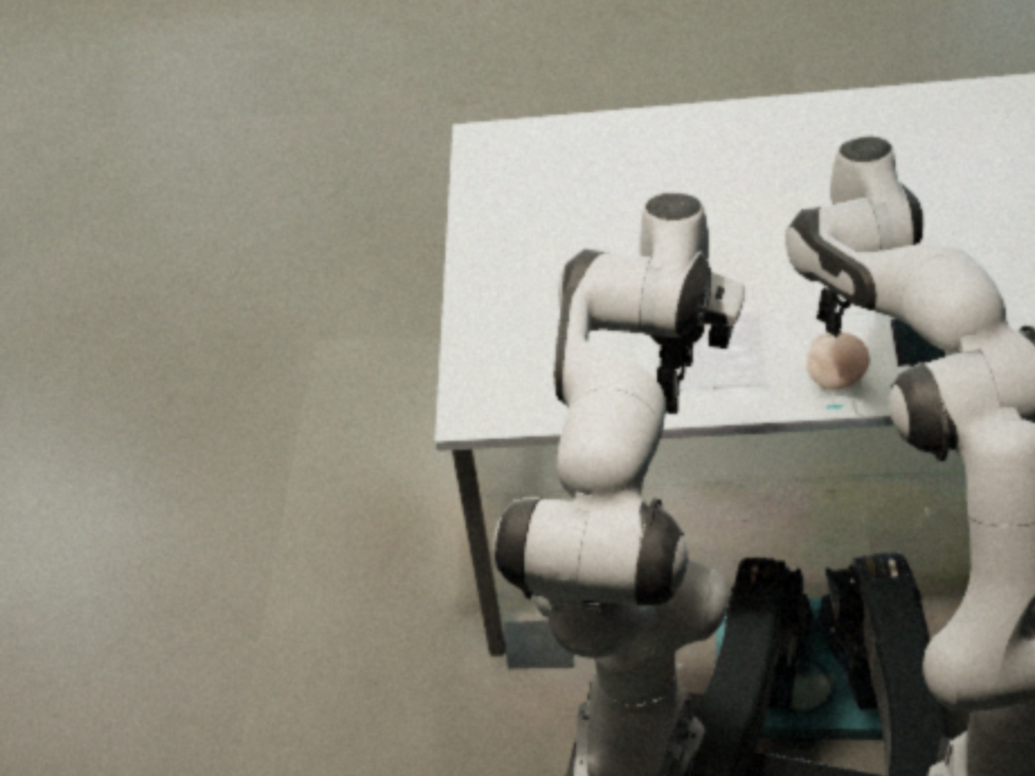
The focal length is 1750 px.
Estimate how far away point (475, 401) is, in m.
2.90
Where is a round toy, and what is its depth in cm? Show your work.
Location: (844, 354)
Edges: (805, 362), (870, 362)
Span in the image = 870 - 805 = 65 px
Real span ~ 9.9 cm
Depth = focal length * real span / span in the image = 1750 * 9.9 / 65 = 266.5 cm
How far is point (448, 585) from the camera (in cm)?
360.3
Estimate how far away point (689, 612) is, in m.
2.23
